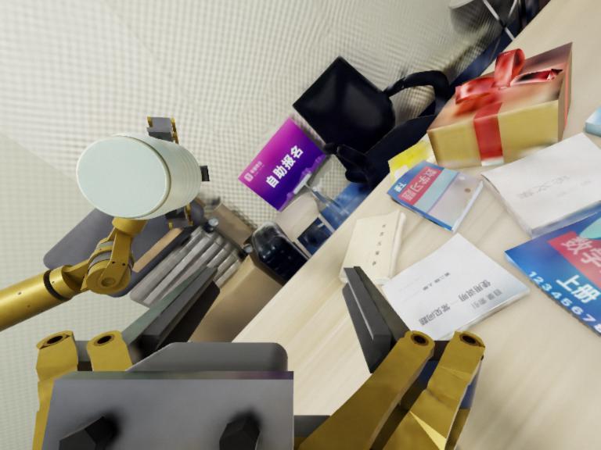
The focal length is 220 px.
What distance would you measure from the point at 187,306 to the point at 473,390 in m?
0.129

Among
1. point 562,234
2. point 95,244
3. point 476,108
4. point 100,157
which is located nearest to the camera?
point 100,157

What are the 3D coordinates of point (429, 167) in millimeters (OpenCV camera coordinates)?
(352, -157, 601)

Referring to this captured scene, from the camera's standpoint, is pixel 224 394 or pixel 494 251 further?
pixel 494 251

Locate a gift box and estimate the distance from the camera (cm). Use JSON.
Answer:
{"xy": [489, 110], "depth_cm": 45.7}

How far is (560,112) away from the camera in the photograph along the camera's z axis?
1.354 feet

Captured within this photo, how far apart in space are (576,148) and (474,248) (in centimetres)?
26.1

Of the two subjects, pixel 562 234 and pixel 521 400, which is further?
pixel 562 234

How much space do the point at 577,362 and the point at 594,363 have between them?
13 mm

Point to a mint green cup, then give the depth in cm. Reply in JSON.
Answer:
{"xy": [156, 183], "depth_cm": 17.5}

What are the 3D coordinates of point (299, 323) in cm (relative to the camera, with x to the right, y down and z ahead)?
(-0.3, 25.3, 56.8)

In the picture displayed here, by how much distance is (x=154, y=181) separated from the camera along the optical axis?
0.573ft

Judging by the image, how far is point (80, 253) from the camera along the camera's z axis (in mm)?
1041

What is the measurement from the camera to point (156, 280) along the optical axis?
1.199 meters

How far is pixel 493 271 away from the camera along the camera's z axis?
0.363 metres

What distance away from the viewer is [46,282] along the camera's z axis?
0.480 metres

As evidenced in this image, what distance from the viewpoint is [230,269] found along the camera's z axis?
1.368m

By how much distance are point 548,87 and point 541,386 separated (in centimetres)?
50.0

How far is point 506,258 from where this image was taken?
37.5 cm
